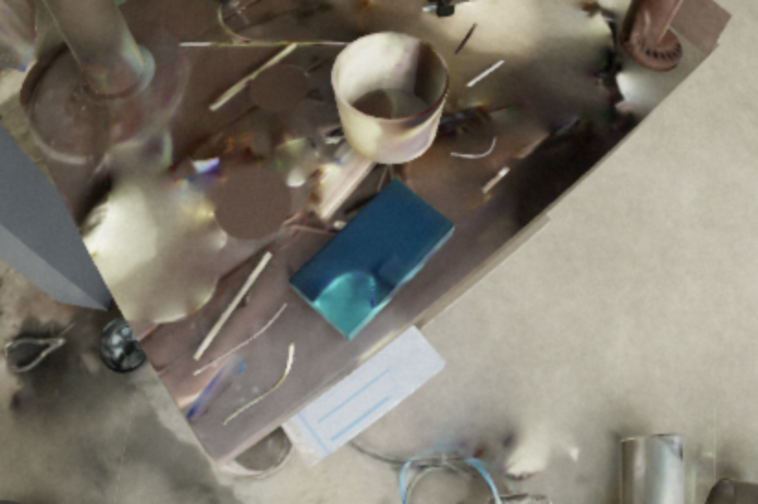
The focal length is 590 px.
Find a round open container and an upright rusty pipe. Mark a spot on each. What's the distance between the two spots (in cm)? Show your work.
Round open container: pixel (409, 96), depth ≈ 60.9 cm
Upright rusty pipe: pixel (646, 35), depth ≈ 59.3 cm
Offset in the image plane ≈ 29.9 cm
Depth offset = 60.9 - 59.3 = 1.6 cm
Total distance = sqrt(offset in the image plane^2 + depth offset^2) = sqrt(29.9^2 + 1.6^2) = 29.9 cm
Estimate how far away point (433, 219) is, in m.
0.521
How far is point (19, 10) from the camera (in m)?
0.262
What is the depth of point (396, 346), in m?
1.039
